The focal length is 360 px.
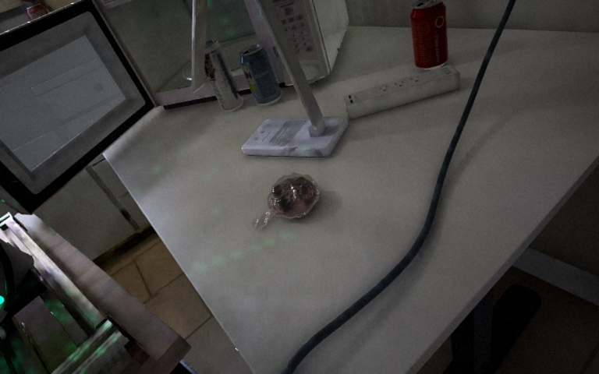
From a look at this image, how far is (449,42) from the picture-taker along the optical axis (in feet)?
2.622

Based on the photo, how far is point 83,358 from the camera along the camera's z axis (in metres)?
0.385

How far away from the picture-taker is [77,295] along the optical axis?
45.4cm

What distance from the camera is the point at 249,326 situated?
0.389 m

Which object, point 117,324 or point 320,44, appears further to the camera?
point 320,44

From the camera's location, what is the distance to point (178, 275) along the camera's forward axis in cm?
158.6

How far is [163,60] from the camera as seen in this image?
1.022 metres

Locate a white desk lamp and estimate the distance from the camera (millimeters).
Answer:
[296, 142], 624 millimeters

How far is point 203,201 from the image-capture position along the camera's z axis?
23.68 inches

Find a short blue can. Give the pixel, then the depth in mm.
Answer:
(265, 91), 803 mm

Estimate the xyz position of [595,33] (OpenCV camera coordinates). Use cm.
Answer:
(53.2, -27.7, 64.5)

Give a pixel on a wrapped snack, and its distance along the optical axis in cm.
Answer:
(301,190), 48.1 cm

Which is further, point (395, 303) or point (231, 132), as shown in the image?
point (231, 132)

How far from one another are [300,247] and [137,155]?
551mm

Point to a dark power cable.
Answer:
(327, 331)

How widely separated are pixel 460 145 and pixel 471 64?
269 mm

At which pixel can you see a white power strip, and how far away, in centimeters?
[377, 104], 64.5 centimeters

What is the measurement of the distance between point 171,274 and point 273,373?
1394 millimetres

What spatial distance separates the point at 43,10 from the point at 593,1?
1733mm

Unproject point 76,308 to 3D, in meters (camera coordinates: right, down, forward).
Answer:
(-0.282, 0.154, 0.453)

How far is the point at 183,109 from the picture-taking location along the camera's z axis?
3.204ft

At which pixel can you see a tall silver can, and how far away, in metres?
[215, 72], 0.805 metres

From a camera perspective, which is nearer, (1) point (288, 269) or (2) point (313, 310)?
(2) point (313, 310)
